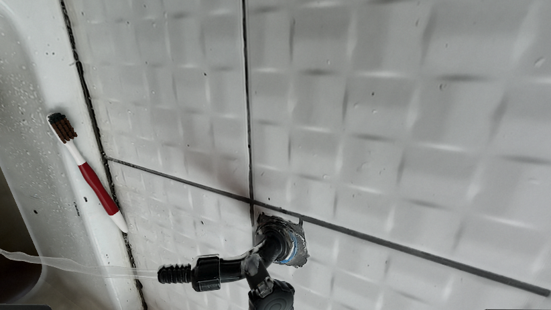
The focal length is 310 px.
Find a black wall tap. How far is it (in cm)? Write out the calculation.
Location: (273, 245)
Opposite edges: (191, 283), (301, 228)
Apparent size = √((301 - 191)² + (283 - 228)²) = 123 px
Real size ≈ 9.5 cm
Distance = focal length × real size / apparent size = 310 × 9.5 / 123 = 23.9 cm
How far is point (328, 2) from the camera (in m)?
0.169
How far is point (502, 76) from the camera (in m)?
0.141
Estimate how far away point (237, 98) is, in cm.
23.0
